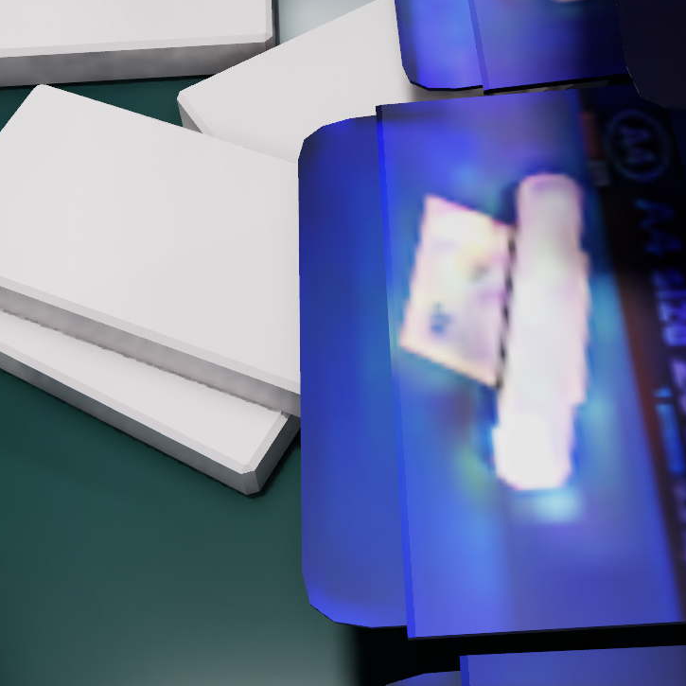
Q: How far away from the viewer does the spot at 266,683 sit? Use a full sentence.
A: The spot at 266,683 lies at roughly 10.0 inches from the camera.
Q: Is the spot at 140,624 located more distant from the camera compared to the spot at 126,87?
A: No.
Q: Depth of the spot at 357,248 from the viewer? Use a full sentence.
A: Seen from the camera, the spot at 357,248 lies at a depth of 9.4 inches.
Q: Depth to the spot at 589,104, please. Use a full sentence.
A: The spot at 589,104 appears at a camera distance of 10.0 inches.
